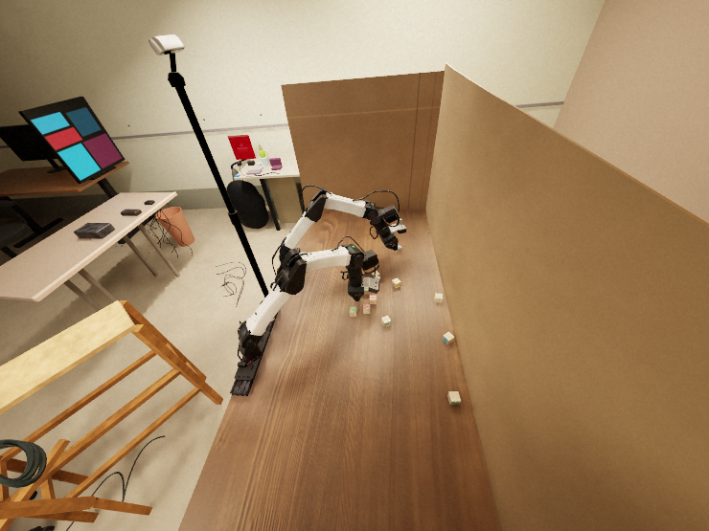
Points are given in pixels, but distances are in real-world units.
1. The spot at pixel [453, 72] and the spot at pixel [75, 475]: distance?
261.9 cm
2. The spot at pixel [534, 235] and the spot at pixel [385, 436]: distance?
68.5 cm
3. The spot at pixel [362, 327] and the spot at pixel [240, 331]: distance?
46.6 cm
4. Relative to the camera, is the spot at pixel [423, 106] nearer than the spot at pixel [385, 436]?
no
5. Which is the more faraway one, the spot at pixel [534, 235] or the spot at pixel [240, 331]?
the spot at pixel [240, 331]
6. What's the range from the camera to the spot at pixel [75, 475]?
131.0 cm
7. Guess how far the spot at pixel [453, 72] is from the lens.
104.5 cm
